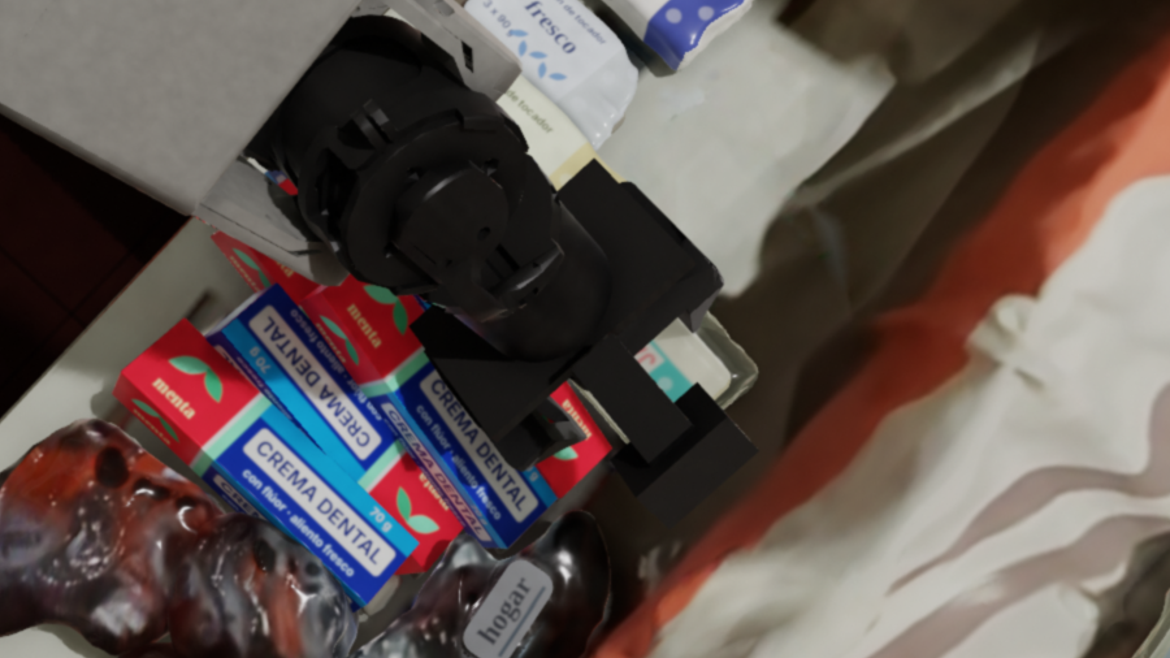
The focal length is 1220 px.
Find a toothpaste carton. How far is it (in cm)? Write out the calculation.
Location: (341, 407)
Edges: (239, 306), (439, 555)
Span in pixels = sqrt((439 - 239)^2 + (555 - 306)^2) = 319 px
Real span: about 14.3 cm
Depth = focal length * real span / span in pixels = 1220 * 14.3 / 319 = 54.7 cm
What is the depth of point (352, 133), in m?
0.339
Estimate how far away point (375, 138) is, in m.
0.331
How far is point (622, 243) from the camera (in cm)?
47.1
